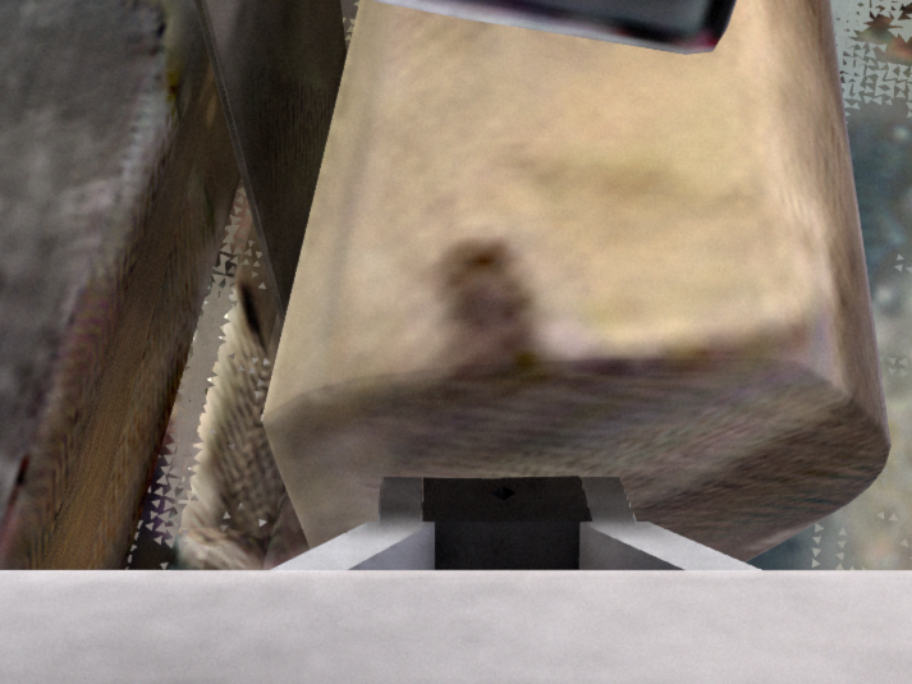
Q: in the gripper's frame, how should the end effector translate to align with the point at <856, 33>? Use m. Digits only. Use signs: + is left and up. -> [-0.081, +0.051]
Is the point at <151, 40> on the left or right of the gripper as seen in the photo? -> left
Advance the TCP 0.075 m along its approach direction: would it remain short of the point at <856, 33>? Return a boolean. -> True
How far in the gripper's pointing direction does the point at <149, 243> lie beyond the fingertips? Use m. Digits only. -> 0.065
